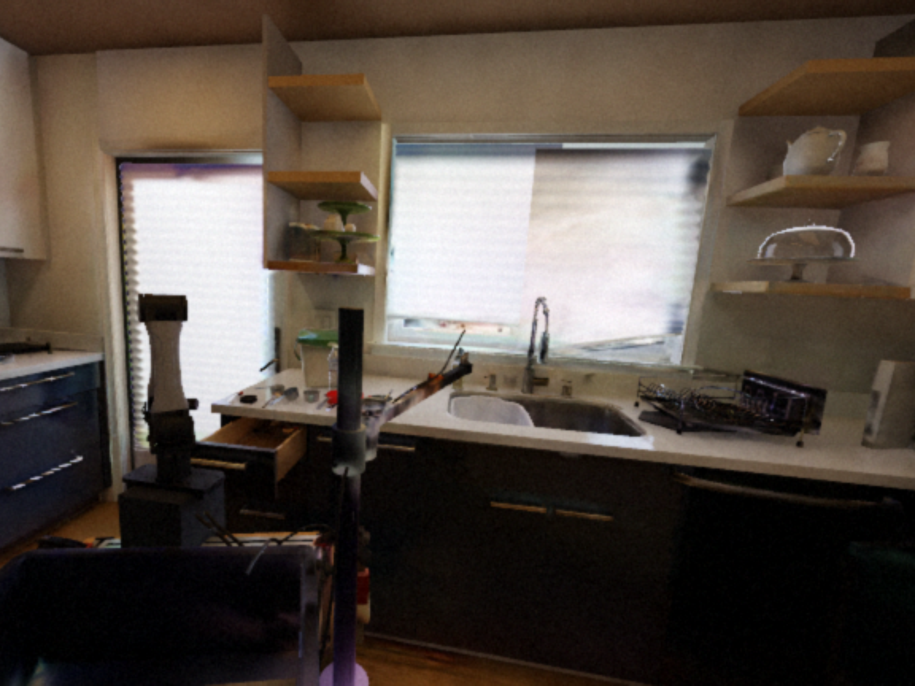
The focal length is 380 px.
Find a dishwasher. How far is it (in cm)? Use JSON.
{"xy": [742, 553], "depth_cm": 116.7}
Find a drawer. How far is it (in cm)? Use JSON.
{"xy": [5, 508], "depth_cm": 172.1}
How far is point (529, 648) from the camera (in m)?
1.313
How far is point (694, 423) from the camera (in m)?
1.276
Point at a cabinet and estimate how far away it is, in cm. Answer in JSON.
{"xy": [463, 593], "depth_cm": 132.3}
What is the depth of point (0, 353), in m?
1.866
